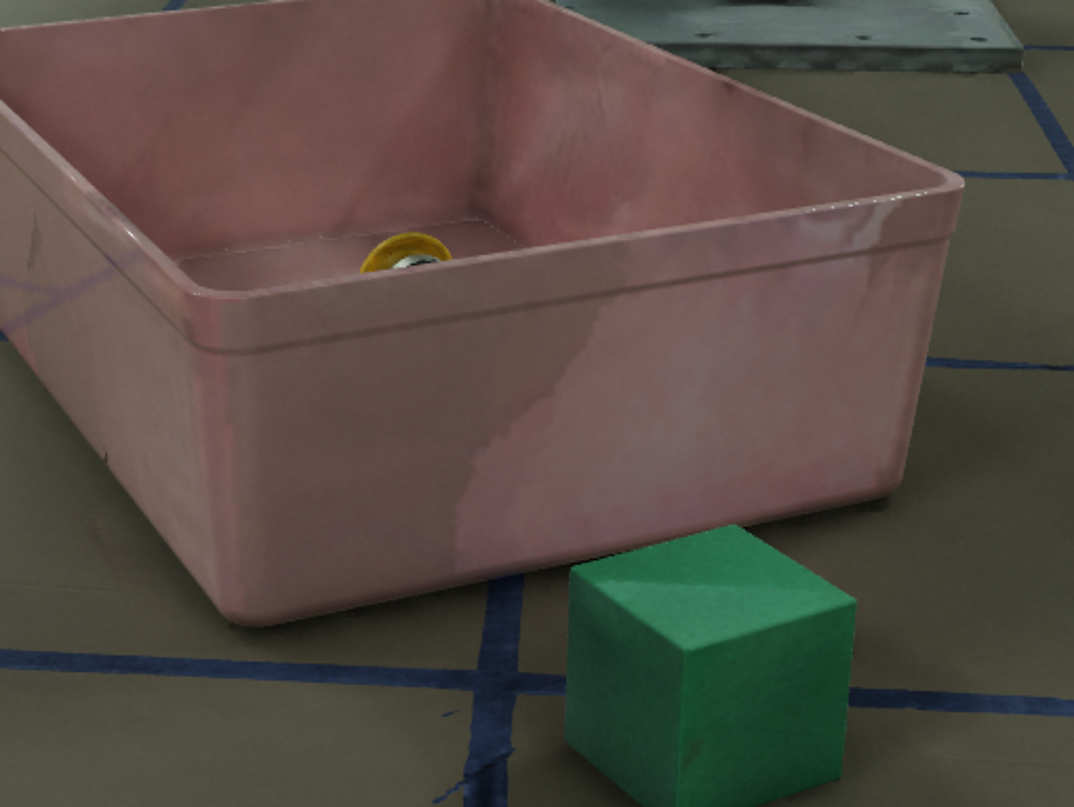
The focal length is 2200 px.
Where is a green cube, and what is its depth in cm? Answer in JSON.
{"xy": [750, 677], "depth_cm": 51.0}
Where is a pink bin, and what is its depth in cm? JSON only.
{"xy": [222, 239], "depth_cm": 89.3}
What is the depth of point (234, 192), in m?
0.889
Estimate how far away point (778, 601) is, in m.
0.517
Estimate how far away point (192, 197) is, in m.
0.882
